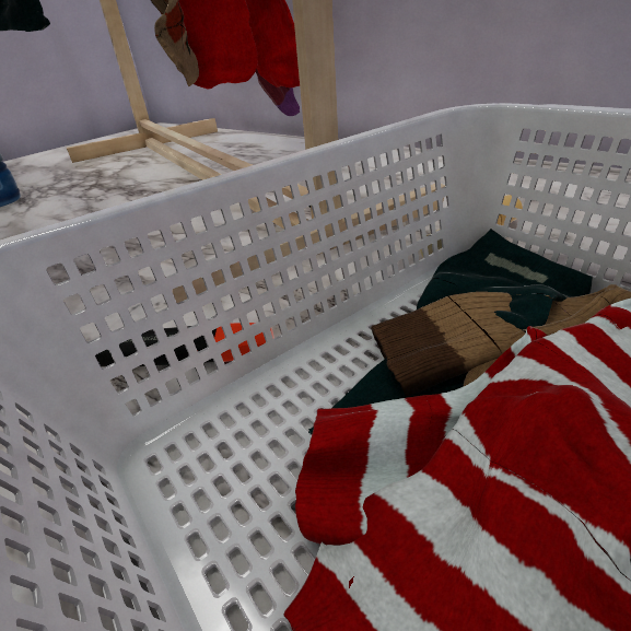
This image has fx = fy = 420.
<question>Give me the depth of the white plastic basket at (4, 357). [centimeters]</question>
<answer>Approx. 15.7 cm.</answer>
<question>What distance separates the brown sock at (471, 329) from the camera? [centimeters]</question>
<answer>Approx. 21.6 cm.</answer>
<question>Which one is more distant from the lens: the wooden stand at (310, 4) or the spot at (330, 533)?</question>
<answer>The wooden stand at (310, 4).</answer>
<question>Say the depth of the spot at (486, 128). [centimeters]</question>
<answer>Approx. 28.8 cm.</answer>
